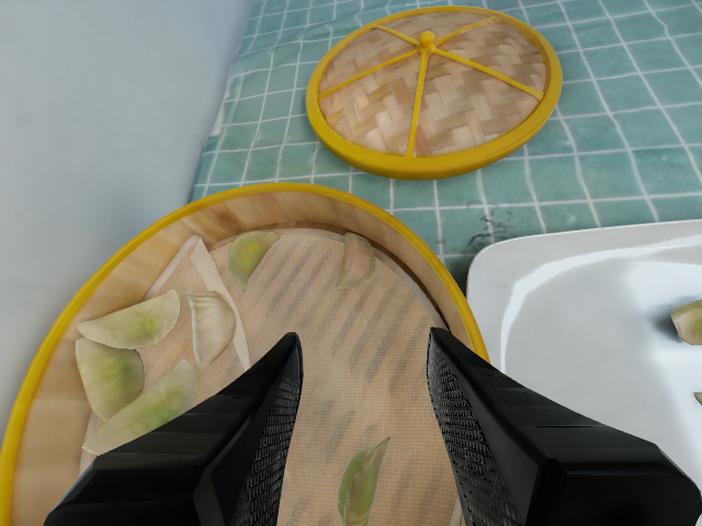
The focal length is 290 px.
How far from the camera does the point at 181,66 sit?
321 mm

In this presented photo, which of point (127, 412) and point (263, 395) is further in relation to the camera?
point (127, 412)

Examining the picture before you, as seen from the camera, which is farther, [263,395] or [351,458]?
[351,458]

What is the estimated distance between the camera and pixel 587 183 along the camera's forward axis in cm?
23.9

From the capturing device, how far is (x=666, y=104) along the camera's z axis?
0.26 meters

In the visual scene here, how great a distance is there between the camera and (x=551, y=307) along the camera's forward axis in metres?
0.20

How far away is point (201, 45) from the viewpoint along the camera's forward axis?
0.36 meters

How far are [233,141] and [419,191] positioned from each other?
0.736 ft

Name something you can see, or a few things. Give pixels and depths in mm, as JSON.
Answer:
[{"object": "green dumpling", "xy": [261, 242], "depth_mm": 222}, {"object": "white dumpling", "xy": [207, 315], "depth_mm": 188}, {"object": "bamboo steamer basket", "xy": [51, 400], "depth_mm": 177}, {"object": "bamboo steamer lid", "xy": [400, 72], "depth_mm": 282}, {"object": "peach dumpling", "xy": [354, 265], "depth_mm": 196}]

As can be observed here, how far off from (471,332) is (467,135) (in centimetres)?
19.6

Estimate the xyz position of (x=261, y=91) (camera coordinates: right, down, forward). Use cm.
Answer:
(-11.3, -21.8, 36.8)

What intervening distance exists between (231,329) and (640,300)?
272 millimetres

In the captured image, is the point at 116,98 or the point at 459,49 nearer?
the point at 116,98

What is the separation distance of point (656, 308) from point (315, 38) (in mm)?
461

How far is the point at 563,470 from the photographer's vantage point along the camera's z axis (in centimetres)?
4.1

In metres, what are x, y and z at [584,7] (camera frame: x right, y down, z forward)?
(0.265, -0.291, 0.329)

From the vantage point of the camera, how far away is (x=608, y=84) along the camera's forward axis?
0.28m

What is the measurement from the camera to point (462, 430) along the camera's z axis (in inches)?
3.00
